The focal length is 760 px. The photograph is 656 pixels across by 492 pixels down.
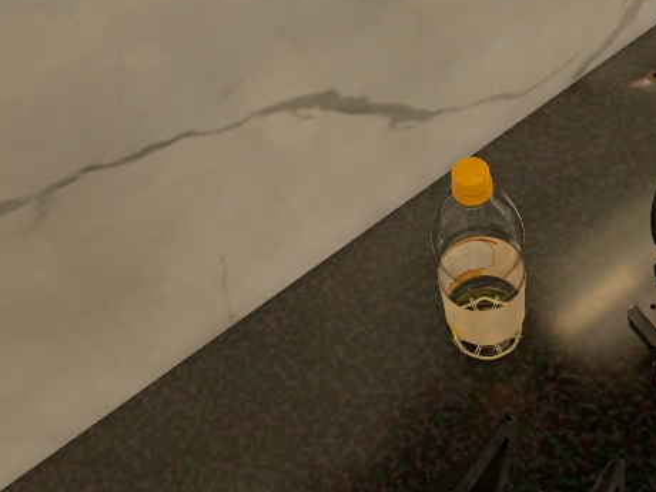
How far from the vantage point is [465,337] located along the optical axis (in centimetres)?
75.8

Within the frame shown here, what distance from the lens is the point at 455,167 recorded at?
593mm

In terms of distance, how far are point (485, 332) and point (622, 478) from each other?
286mm

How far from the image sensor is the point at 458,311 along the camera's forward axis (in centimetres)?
71.4

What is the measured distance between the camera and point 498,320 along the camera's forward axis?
0.714 m

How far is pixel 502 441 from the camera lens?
500 mm

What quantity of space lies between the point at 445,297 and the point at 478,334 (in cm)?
5.7

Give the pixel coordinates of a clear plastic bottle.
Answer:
[481,323]

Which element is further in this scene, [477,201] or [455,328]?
[455,328]

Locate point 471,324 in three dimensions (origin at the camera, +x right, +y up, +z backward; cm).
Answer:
(13.7, -7.4, -72.5)

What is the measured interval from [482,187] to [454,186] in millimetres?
22

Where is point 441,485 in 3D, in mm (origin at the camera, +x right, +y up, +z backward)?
(73, -152, -485)

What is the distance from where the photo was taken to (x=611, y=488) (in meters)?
0.442

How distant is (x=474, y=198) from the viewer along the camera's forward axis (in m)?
0.591

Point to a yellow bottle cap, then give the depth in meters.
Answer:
(464,176), 0.587 meters

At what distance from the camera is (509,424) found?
19.79 inches
